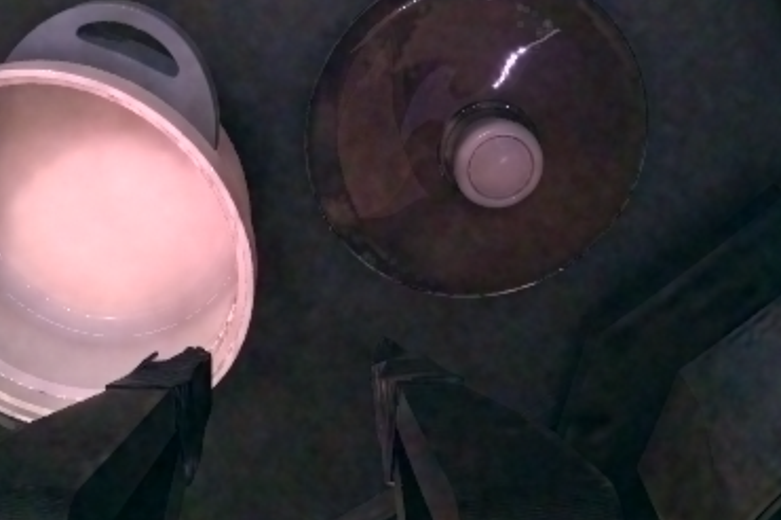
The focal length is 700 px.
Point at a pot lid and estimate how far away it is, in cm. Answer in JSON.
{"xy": [446, 81], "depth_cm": 20.1}
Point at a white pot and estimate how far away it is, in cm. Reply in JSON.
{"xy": [83, 246], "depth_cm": 23.7}
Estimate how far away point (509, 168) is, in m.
0.196
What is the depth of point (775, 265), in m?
0.220
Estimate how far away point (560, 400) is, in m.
0.280
